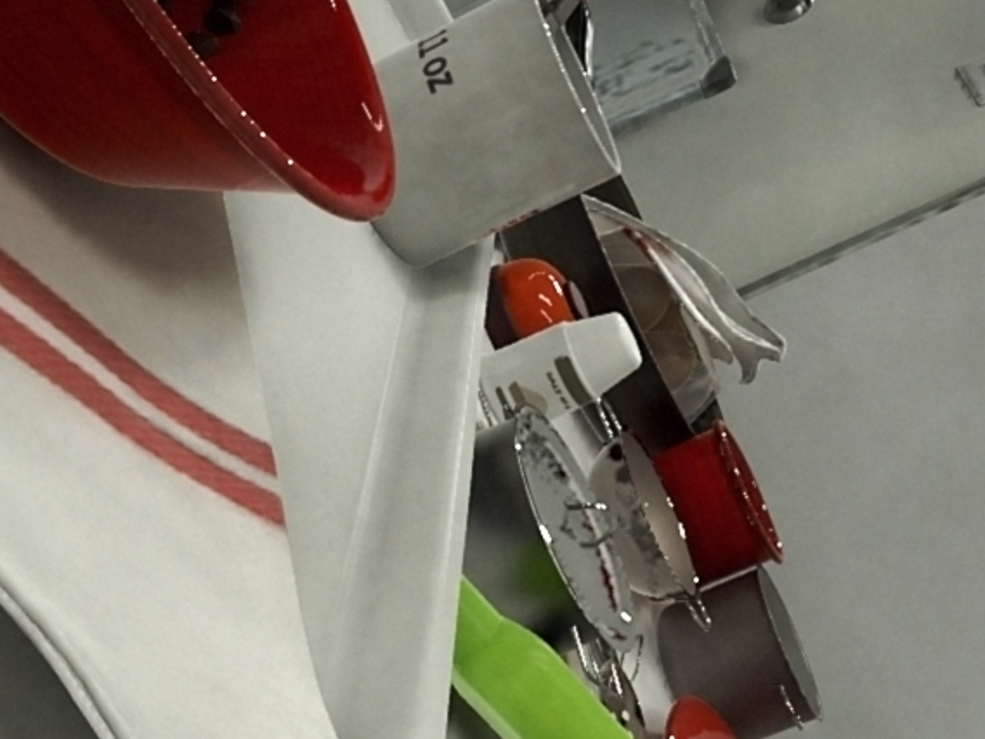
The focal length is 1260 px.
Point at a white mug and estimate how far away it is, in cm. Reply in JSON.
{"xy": [462, 122], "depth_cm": 47.5}
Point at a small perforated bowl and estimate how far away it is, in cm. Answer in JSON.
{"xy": [639, 521], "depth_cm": 59.7}
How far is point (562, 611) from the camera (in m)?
0.45
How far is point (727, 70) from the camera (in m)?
1.45
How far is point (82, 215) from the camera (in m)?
0.28
